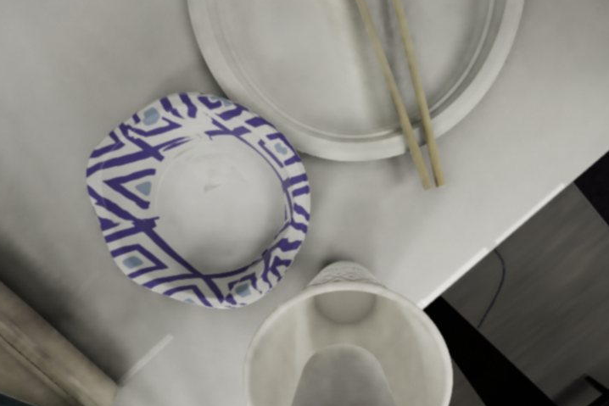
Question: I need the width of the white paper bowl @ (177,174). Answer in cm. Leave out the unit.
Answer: 15.2

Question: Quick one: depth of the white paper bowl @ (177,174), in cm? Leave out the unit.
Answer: 20.7

